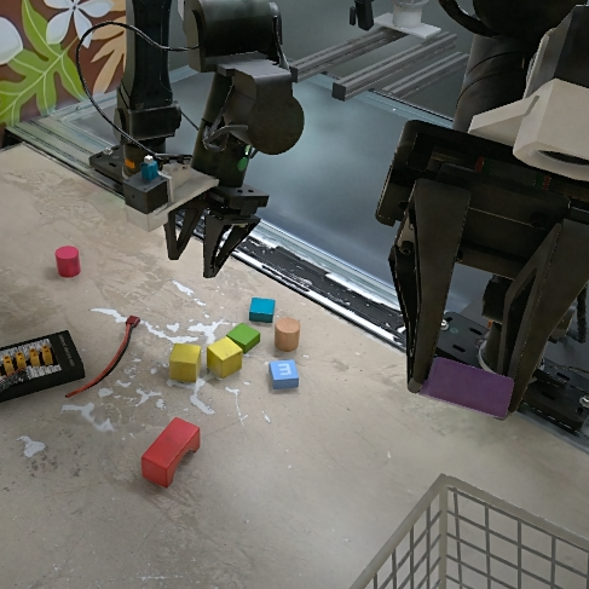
- What's the camera's distance to the purple block at column 454, row 387, in inches? Number only.
= 11.4
- Along the viewing direction, how far away is the blue letter block at column 282, row 380, in inches? Number only.
= 33.3
- Out of the red block at column 165, row 448 and the surface at column 367, row 71, which one is the farther away?
= surface at column 367, row 71
- Camera-to-surface at column 202, row 467 range, in inches? Number only.
= 30.1
